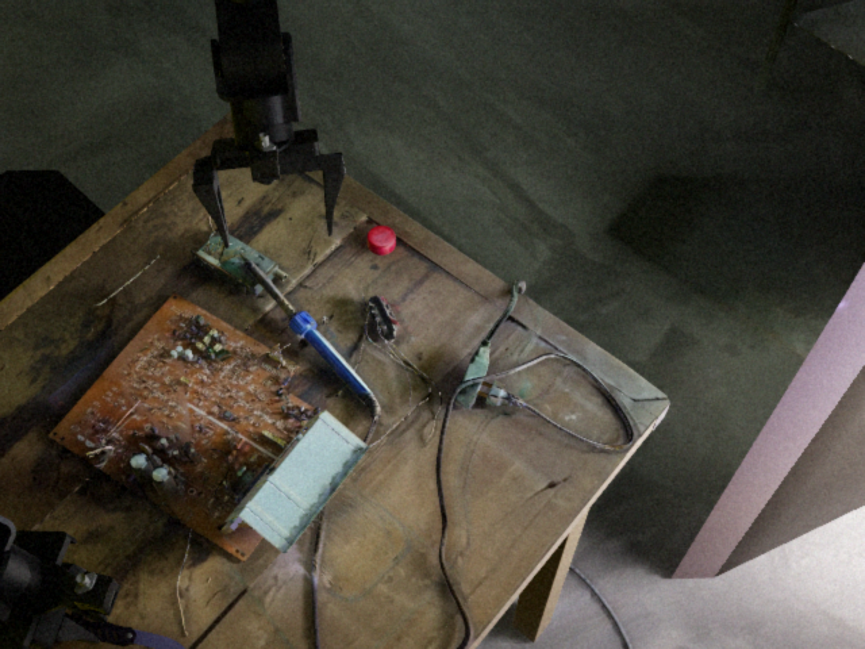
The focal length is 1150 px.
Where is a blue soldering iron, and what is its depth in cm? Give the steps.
Location: (298, 323)
Endpoints: (242, 258), (379, 407)
Apparent size = √((379 - 242)² + (407 - 258)²) = 202 px
Real size ≈ 22.0 cm
Distance from the camera = focal length · real size / apparent size = 1150 · 22.0 / 202 = 125.2 cm
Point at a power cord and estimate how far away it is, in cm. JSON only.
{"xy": [581, 367], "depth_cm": 117.3}
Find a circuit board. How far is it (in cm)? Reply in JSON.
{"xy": [195, 409], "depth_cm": 115.1}
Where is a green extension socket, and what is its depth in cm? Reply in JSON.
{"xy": [476, 364], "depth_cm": 115.5}
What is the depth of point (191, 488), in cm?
110.8
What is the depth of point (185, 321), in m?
1.203
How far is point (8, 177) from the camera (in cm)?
196.5
